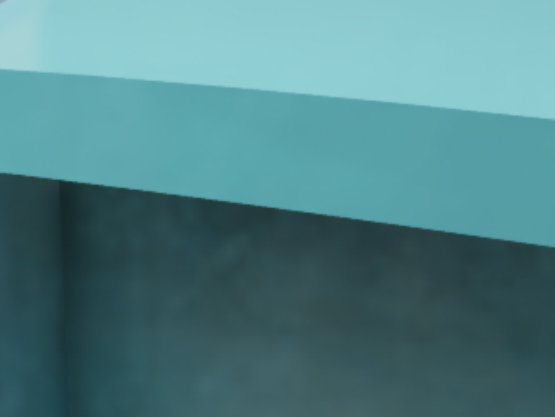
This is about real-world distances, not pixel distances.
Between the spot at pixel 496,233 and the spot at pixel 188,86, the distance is 0.037 m.
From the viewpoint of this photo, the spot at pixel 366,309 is 0.221 m away.
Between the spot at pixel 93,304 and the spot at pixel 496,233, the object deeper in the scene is the spot at pixel 93,304.
